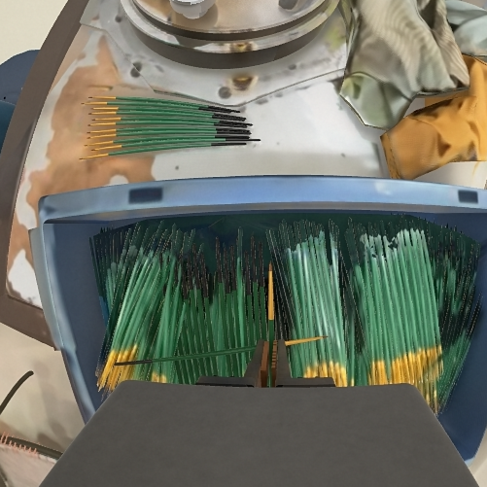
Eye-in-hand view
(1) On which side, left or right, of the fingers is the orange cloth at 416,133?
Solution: right
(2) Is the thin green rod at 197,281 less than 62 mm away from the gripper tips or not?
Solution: no
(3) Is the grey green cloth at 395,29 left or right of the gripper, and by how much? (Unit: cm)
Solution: right by 12.2 cm
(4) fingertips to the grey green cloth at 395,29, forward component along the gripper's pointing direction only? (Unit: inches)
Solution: about 4.0 in
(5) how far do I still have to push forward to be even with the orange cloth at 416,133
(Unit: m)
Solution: about 0.099 m
